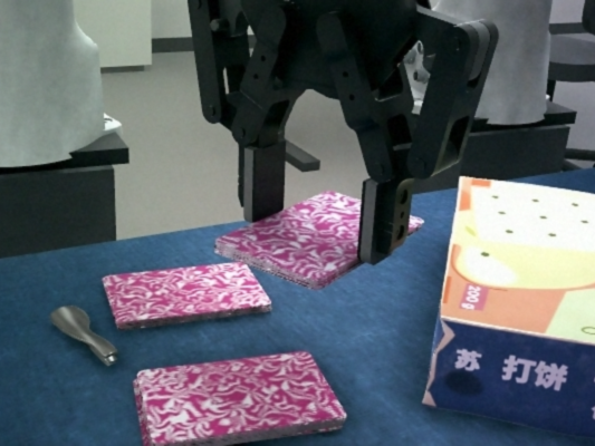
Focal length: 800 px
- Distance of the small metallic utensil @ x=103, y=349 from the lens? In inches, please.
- 15.6 in.
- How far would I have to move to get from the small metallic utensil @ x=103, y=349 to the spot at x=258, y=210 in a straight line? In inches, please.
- 4.3 in.
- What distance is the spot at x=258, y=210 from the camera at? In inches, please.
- 14.5 in.
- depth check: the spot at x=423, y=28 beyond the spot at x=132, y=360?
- Nope.
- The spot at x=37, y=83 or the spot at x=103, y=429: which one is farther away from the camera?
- The spot at x=37, y=83.
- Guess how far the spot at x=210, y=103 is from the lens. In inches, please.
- 14.2 in.
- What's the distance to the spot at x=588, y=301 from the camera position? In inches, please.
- 15.2 in.
